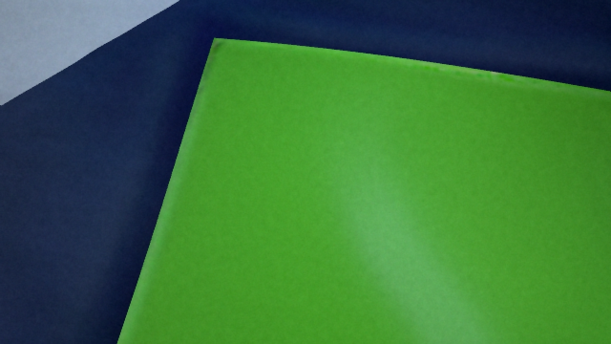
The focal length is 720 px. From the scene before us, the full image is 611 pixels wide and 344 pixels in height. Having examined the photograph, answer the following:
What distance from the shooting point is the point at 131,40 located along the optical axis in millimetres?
302

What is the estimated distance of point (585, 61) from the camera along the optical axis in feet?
0.910

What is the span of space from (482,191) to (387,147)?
34 millimetres

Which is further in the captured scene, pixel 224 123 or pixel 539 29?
pixel 539 29

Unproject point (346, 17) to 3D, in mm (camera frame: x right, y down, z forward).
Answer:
(17, -64, 296)

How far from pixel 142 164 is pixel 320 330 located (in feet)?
0.340

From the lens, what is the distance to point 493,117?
0.238 meters

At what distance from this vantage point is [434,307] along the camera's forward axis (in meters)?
0.215

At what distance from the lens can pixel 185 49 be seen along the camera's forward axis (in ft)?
0.975

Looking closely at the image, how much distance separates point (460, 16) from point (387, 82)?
0.217ft

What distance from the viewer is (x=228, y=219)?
231 mm

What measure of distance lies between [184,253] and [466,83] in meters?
0.109

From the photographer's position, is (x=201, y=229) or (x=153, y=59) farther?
(x=153, y=59)

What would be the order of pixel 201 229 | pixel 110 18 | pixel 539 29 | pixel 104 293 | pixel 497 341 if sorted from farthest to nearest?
1. pixel 110 18
2. pixel 539 29
3. pixel 104 293
4. pixel 201 229
5. pixel 497 341

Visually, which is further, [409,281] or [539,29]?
[539,29]

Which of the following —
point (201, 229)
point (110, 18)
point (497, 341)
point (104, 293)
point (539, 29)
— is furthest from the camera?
point (110, 18)

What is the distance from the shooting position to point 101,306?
0.834ft

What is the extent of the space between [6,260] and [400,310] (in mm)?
148

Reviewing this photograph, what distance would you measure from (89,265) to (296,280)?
85mm

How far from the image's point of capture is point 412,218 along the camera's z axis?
227mm

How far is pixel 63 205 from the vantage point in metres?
0.272

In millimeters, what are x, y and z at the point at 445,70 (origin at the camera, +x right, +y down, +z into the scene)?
(48, -35, 246)

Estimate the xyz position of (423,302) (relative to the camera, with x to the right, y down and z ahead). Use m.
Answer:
(0.035, 0.039, 0.216)
